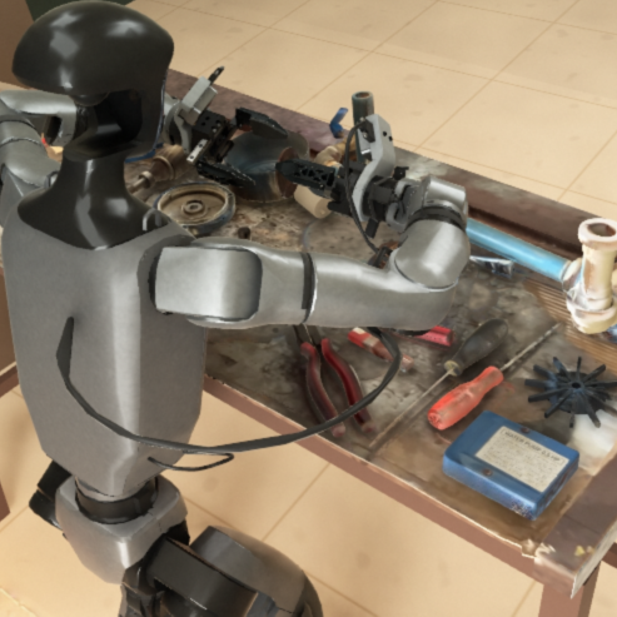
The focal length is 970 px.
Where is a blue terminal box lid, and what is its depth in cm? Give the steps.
Position in the image: (518, 473)
Edges: (459, 434), (560, 489)
Span in the image = sqrt((560 - 459)^2 + (489 - 434)^2) = 115 px
Real span ≈ 10.3 cm
Distance from the camera = focal length * real span / span in the image = 970 * 10.3 / 115 = 86.9 cm
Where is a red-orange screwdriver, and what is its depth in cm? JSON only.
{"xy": [442, 411], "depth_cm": 96.9}
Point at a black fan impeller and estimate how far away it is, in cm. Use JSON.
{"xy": [558, 386], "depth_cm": 100.7}
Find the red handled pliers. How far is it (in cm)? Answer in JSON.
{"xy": [309, 336], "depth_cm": 110.3}
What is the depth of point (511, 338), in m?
1.084
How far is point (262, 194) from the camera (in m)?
1.343
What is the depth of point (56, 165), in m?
1.033
